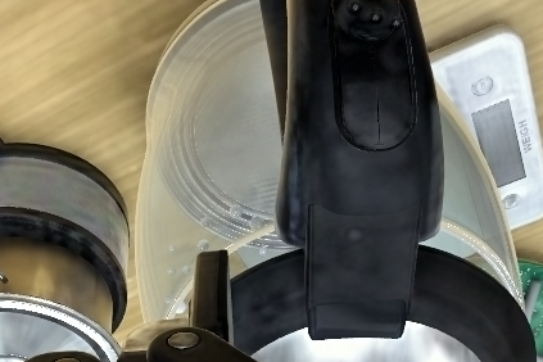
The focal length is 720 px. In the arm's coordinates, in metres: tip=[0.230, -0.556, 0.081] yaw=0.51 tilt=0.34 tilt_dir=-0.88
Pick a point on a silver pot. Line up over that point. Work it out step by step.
Silver pot: at (40, 259)
Going straight down, the gripper lands at: (383, 212)
Offset right in the image ~ -0.135 m
Offset up in the image ~ -0.132 m
Image right, in the arm's axes = (cos(yaw), sin(yaw)) = (cos(0.51), sin(0.51)) = (0.873, 0.488)
Image up, in the arm's axes = (-sin(yaw), cos(yaw)) = (-0.488, 0.873)
Move = offset right * image right + offset up * image up = -0.135 * (0.873, 0.488) + (-0.132) * (-0.488, 0.873) = (-0.053, -0.181) m
New position = tip + move = (0.230, -0.556) + (-0.053, -0.181) = (0.177, -0.737) m
Distance to move = sqrt((-0.053)**2 + (-0.181)**2) = 0.189 m
Already lined up (within 0.02 m)? 0.189 >= 0.02, so no
